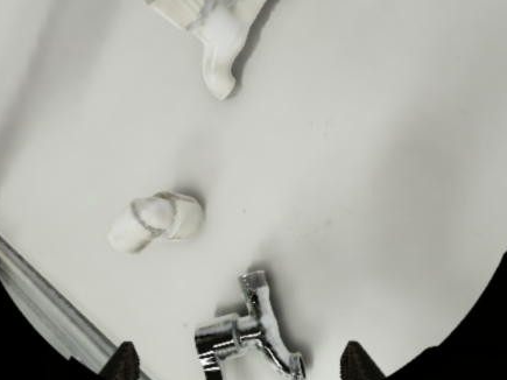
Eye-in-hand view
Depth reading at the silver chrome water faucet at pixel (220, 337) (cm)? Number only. 20.4
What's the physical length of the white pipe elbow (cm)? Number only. 7.4
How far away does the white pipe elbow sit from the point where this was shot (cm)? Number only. 22.2
